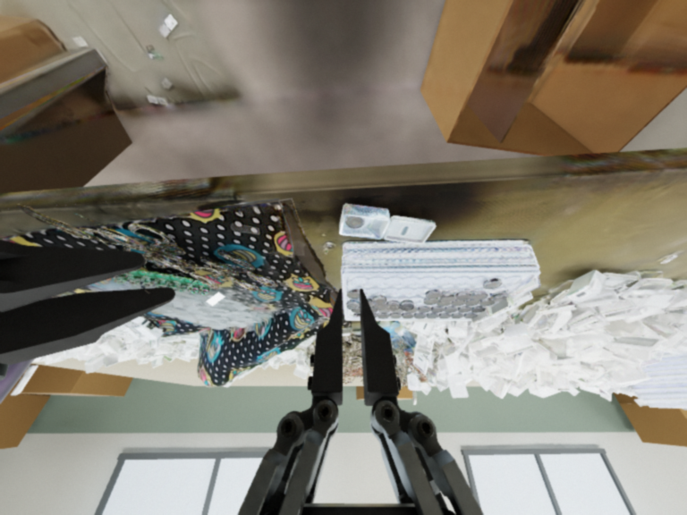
Nearer to camera: the green circuit board strip at (154, 278), or the white case at (421, 227)? Answer in a sentence.

When the green circuit board strip at (154, 278) and the white case at (421, 227) are compared by distance to the camera, the closer is the white case.

Along the viewing direction, how far away is the surface at (610, 335)? Answer in a sentence.

The distance between the lens and the surface at (610, 335) is 8.5 inches.

Along the viewing direction, how far away is the surface at (354, 282)? Answer in a sentence.

The range from the camera to the surface at (354, 282) is 6.2 inches.

Is the surface at (301, 256) farther from the camera than the surface at (70, 272)?

Yes

Tell which is farther away: the surface at (409, 375) or the surface at (150, 265). Answer in a sentence.

Of the pair the surface at (409, 375) and the surface at (150, 265), the one farther out is the surface at (409, 375).

Tell me how far into the scene the surface at (178, 260) sits, measured from the camera. Answer in a sentence.

The surface at (178, 260) is at a depth of 6.3 inches.

How far apart, point to point, are the green circuit board strip at (154, 278) and the white case at (421, 227)? Answer in a sentence.

The segment joining the green circuit board strip at (154, 278) and the white case at (421, 227) has a length of 8.3 inches.

